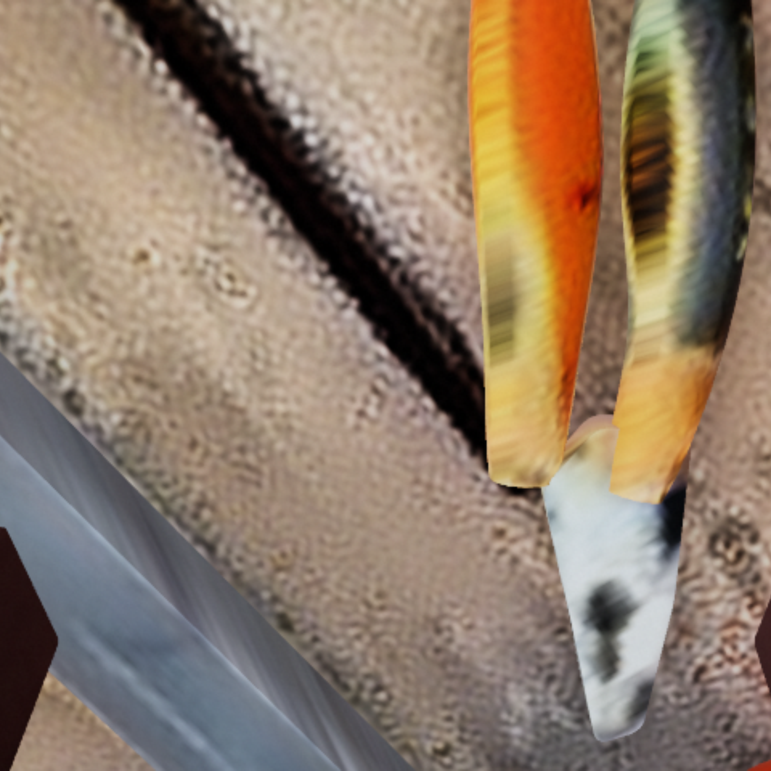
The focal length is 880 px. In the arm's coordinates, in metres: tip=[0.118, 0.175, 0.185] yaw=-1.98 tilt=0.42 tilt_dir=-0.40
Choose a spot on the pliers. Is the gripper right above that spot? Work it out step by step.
Pliers: pixel (535, 190)
Spot straight below the gripper: (422, 370)
Error right in the image ≈ 0.024 m
Error up in the image ≈ 0.043 m
Image right, in the arm's axes = (cos(yaw), sin(yaw)) = (cos(-1.98), sin(-1.98)) = (-0.398, -0.917)
Image up, in the arm's axes = (-sin(yaw), cos(yaw)) = (0.917, -0.398)
Move = error right · image right + error up · image up = 0.024 · (-0.398, -0.917) + 0.043 · (0.917, -0.398) = (0.030, -0.039) m
Goal = tip + move = (0.118, 0.175) + (0.030, -0.039) = (0.148, 0.136) m
Distance to move = √(0.030² + (-0.039)²) = 0.049 m
Lined up (within 0.02 m)? 0.049 ≥ 0.02, so no
